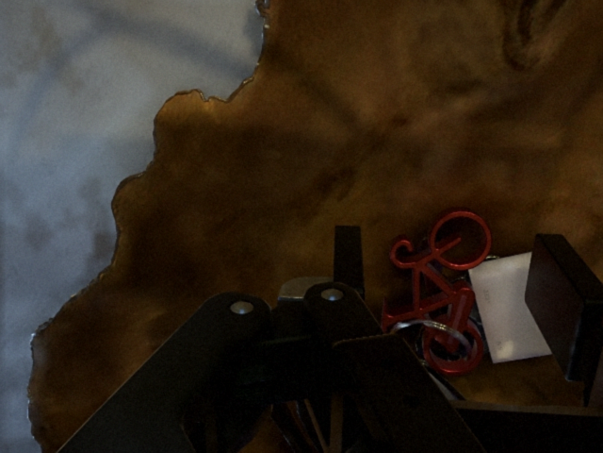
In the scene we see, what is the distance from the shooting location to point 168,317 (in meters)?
0.193

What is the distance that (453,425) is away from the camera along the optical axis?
8.1 centimetres

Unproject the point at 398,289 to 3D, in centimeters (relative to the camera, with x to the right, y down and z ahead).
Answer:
(3.4, 2.2, 20.6)

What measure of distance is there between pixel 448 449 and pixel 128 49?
0.158 m

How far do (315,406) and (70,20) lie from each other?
0.141 meters

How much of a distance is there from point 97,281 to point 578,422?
12.4cm

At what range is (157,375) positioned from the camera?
0.097 metres

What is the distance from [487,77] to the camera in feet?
0.476

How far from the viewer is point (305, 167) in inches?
6.93

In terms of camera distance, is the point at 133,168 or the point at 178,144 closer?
the point at 178,144

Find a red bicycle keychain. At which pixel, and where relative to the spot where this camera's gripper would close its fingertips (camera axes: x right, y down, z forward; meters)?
[451,300], offset (0.009, 0.015, 0.024)

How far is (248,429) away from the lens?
0.117m

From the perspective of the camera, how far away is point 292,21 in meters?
0.143

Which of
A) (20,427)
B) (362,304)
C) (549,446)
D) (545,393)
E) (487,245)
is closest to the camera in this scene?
(549,446)

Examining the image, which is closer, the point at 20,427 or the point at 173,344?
the point at 173,344

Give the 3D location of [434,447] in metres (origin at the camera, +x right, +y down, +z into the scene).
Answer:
(0.017, 0.029, 0.077)

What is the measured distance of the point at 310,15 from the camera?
5.62 inches

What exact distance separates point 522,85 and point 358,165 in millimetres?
54
